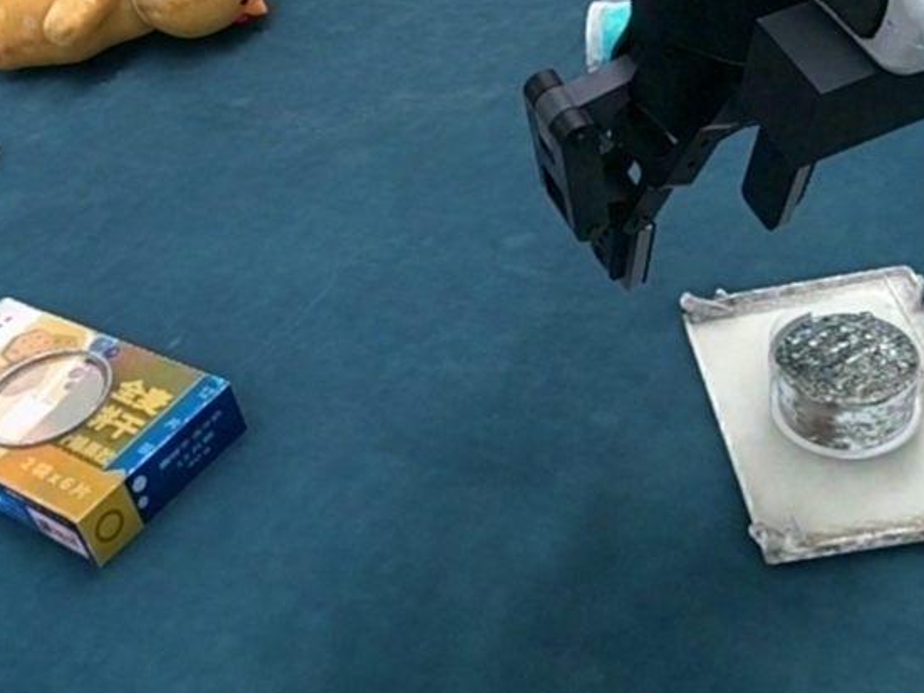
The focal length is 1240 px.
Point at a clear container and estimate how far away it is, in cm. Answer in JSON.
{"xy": [901, 416], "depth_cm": 44.7}
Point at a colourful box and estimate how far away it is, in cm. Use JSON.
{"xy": [74, 480], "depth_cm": 49.3}
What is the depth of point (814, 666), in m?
0.40
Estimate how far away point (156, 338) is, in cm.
60.4
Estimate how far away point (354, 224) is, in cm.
65.1
